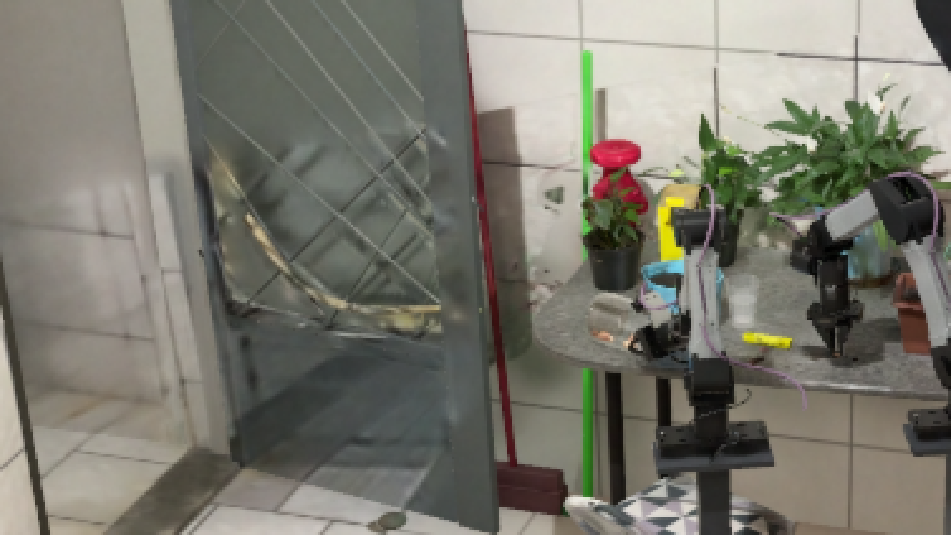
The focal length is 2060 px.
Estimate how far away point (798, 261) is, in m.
3.960
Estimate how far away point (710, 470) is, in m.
3.644
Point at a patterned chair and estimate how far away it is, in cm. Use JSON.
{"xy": [669, 531], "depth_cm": 407.1}
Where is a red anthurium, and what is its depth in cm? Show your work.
Location: (616, 248)
Opposite edges: (583, 240), (645, 236)
Span in the image = √((645 − 583)² + (240 − 236)²) = 62 px
Actual span ≈ 13.4 cm
Distance from the camera = focal length × actual span ÷ span in the image = 2060 × 13.4 ÷ 62 = 445.2 cm
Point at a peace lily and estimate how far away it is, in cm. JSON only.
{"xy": [841, 160], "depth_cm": 424.3}
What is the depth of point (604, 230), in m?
4.367
